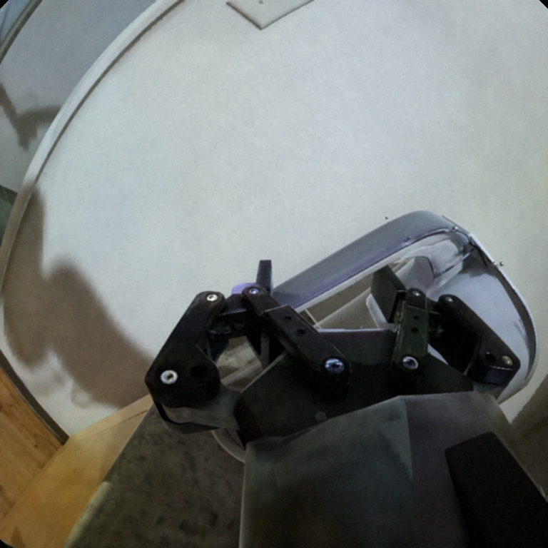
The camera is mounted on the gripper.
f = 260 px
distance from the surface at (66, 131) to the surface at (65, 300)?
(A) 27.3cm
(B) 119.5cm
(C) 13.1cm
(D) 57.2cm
(A) 27.3cm
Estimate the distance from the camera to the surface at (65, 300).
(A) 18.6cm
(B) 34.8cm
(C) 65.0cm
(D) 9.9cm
(B) 34.8cm
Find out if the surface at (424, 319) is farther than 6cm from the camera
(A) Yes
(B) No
(A) Yes
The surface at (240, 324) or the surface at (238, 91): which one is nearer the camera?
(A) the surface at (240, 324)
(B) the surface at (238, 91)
(A) the surface at (240, 324)
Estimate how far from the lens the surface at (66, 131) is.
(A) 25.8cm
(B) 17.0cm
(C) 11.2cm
(A) 25.8cm
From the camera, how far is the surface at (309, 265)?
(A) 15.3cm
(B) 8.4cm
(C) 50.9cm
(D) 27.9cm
(D) 27.9cm
